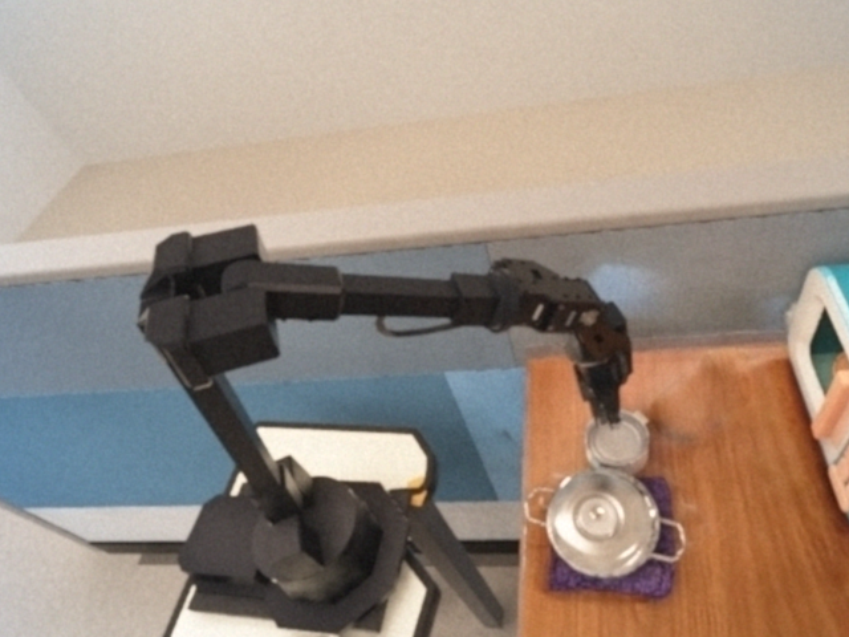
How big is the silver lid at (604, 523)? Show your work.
Physical size: about 9.5 cm
Edge pixels: (548, 523), (651, 523)
Apparent size = 651 - 548 = 103 px
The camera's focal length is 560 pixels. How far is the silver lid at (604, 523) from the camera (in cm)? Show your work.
Depth = focal length * physical size / apparent size = 560 * 9.5 / 103 = 51.7 cm
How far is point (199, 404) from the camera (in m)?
0.374
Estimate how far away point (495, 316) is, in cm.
41.1
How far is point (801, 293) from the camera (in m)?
0.588
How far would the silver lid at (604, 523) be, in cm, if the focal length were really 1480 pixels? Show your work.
Depth = focal length * physical size / apparent size = 1480 * 9.5 / 103 = 136.5 cm
